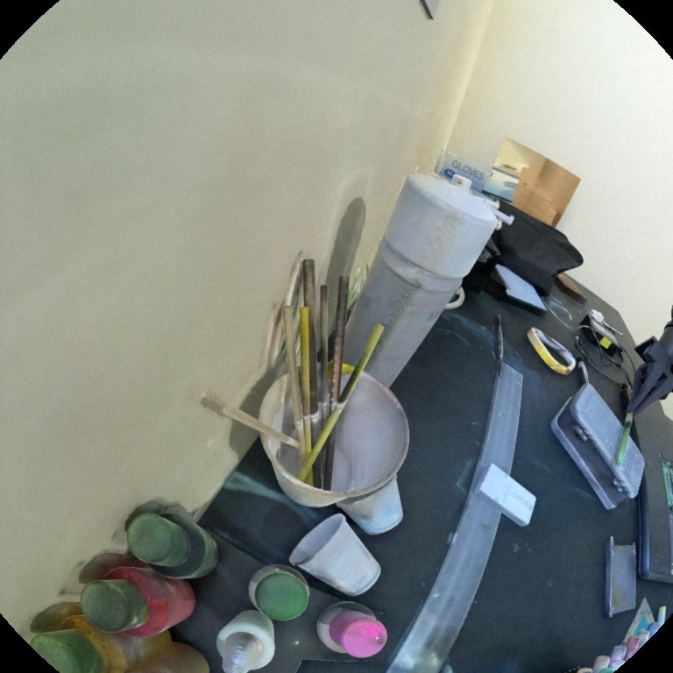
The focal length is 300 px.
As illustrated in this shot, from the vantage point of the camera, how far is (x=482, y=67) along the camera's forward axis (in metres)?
0.531

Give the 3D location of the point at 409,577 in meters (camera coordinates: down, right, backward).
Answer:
(0.191, 0.058, -0.180)

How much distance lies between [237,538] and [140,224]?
8.54 inches

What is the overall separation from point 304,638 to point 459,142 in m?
1.047

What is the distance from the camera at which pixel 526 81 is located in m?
0.502

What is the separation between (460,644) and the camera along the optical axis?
0.135m

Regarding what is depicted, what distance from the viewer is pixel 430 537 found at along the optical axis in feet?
0.679

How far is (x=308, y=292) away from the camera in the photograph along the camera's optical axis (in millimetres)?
174

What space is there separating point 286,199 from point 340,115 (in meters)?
0.056

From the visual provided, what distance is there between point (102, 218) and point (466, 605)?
316 mm

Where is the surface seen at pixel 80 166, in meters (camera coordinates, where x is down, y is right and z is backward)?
(-0.033, -0.050, -0.037)

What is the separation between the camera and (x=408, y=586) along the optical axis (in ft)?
0.572

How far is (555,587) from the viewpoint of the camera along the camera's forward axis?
0.550 feet

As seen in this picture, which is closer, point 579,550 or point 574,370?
point 579,550

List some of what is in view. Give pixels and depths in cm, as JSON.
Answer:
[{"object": "paint brush", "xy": [307, 289], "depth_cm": 17.4}, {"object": "clear ruler", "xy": [456, 587], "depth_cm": 17.3}, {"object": "tape roll", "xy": [563, 370], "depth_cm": 39.3}, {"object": "lidded parts box", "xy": [599, 439], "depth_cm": 25.4}]

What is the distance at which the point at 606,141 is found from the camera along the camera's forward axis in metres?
0.480

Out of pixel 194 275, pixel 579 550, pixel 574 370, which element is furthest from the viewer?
pixel 574 370

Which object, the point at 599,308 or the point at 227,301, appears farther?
the point at 599,308
